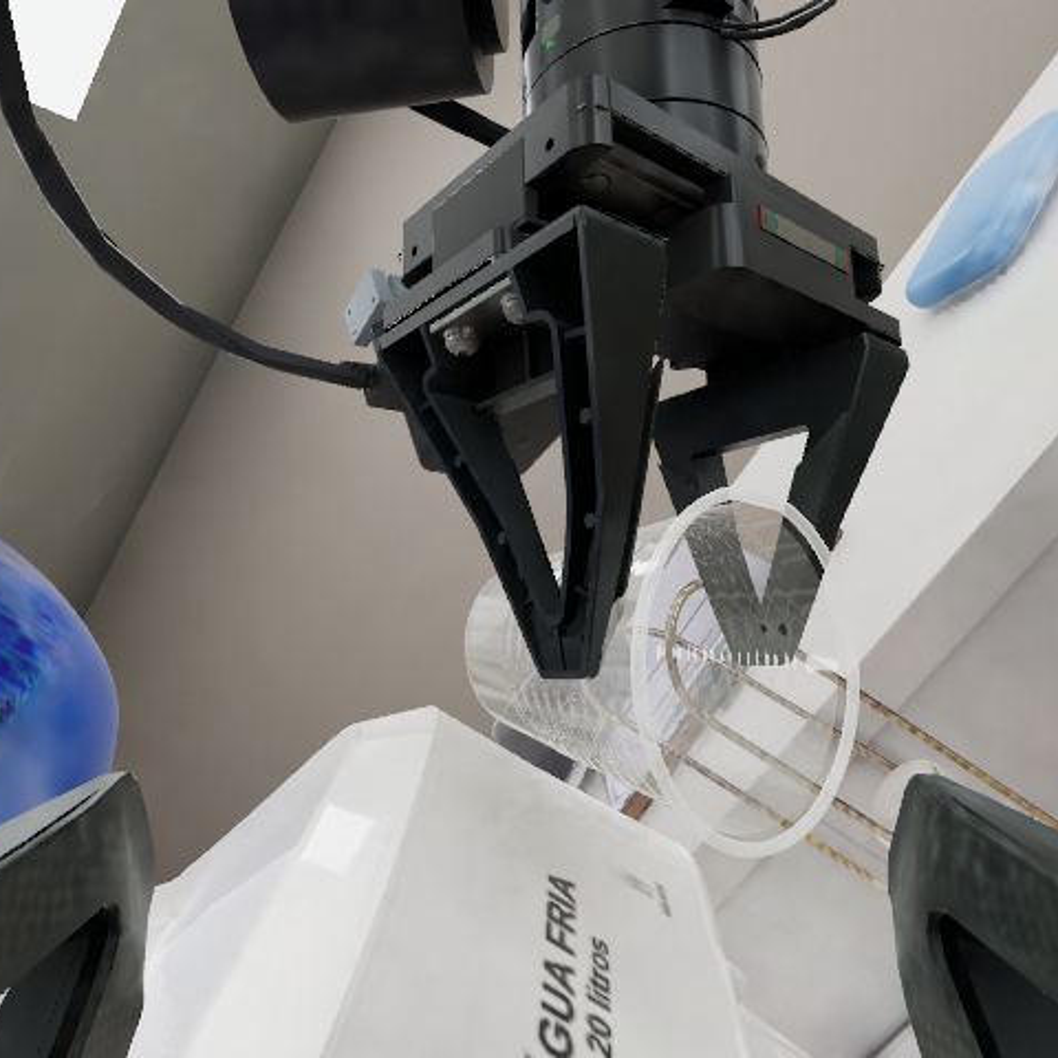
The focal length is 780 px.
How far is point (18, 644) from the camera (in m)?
0.201
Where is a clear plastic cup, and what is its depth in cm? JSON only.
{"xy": [748, 730], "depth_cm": 18.2}
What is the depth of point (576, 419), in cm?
14.0
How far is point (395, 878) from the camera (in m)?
0.163
